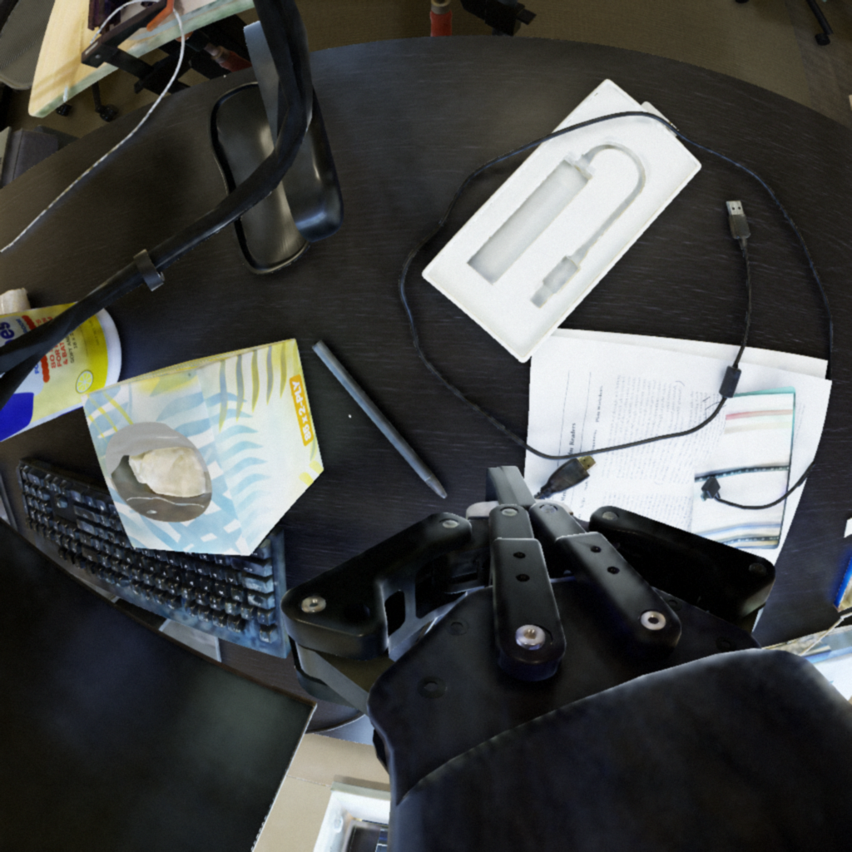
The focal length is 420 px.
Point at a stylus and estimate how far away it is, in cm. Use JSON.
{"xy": [389, 433], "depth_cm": 32.1}
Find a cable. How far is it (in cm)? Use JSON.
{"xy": [571, 476], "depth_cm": 30.5}
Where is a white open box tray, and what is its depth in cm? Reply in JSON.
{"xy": [588, 175], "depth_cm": 24.3}
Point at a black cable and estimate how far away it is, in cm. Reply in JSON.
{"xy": [730, 370], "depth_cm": 26.3}
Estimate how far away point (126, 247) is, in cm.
31.0
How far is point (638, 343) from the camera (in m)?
0.282
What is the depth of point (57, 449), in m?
0.400
